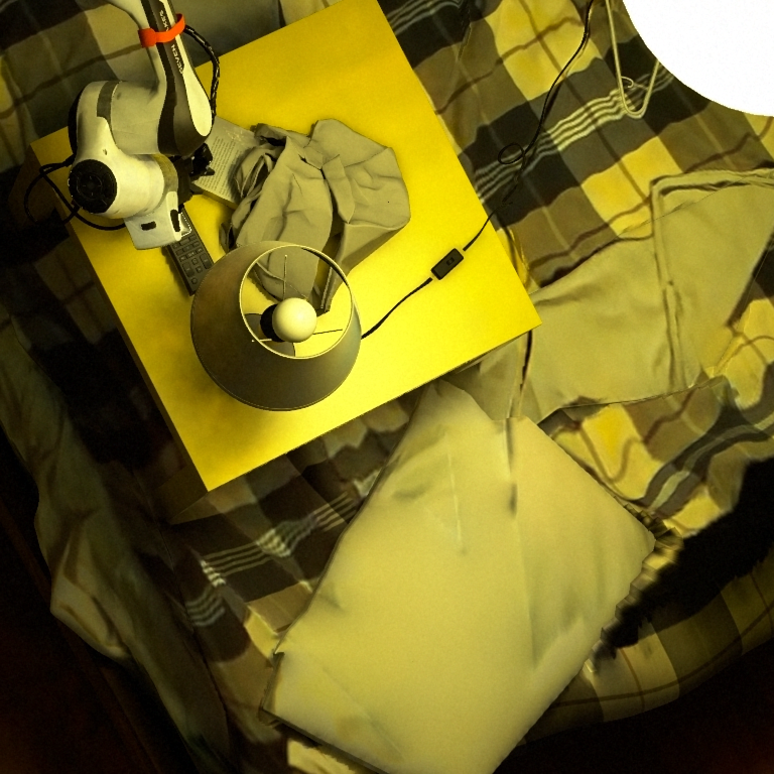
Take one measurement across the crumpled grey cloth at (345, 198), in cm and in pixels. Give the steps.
Physical size ≈ 25.8 cm
Endpoints: (231, 176), (410, 211)
Apparent size = √((410 - 231)² + (211 - 176)²) = 182 px
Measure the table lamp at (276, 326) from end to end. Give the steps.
Physical size ≈ 22.9 cm
Endpoints: (190, 326), (361, 326)
Apparent size = 361 - 190 = 171 px
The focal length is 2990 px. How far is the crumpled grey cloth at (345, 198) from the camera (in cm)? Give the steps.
Distance from the camera = focal length × physical size / apparent size = 2990 × 25.8 / 182 = 423.9 cm
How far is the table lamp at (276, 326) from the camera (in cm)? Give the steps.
Distance from the camera = focal length × physical size / apparent size = 2990 × 22.9 / 171 = 400.4 cm
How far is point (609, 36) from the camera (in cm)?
486.7
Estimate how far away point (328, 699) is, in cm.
451.7
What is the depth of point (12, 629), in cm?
515.1
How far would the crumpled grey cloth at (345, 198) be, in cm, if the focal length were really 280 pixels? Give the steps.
Distance from the camera = focal length × physical size / apparent size = 280 × 25.8 / 182 = 39.7 cm
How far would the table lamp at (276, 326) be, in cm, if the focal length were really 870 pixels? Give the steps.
Distance from the camera = focal length × physical size / apparent size = 870 × 22.9 / 171 = 116.5 cm
